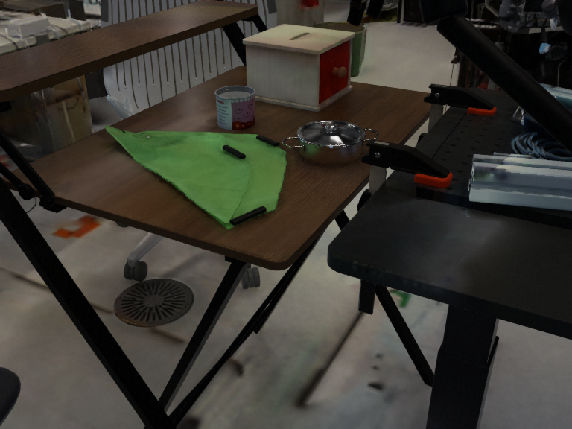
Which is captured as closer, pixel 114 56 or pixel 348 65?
pixel 114 56

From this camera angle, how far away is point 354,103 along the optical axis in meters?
1.076

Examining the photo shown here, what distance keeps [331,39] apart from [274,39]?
100mm

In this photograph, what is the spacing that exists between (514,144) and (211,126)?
1.547 feet

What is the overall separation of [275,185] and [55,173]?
1.022ft

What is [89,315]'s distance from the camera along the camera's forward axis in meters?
0.836

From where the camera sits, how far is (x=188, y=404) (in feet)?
2.990

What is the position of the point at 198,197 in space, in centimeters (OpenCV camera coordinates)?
(-11.0, -2.1, 75.5)

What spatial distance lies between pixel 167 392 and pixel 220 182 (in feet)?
1.220

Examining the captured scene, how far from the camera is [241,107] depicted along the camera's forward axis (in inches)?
37.47

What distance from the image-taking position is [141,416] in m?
0.854

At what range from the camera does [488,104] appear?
873 millimetres

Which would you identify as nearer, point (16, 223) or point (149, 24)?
point (16, 223)

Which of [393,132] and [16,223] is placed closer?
[16,223]

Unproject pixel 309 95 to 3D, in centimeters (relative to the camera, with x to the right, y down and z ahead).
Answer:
(4.1, -20.6, 103.8)

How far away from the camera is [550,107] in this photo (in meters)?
0.306

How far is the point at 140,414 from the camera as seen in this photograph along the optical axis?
85.4cm
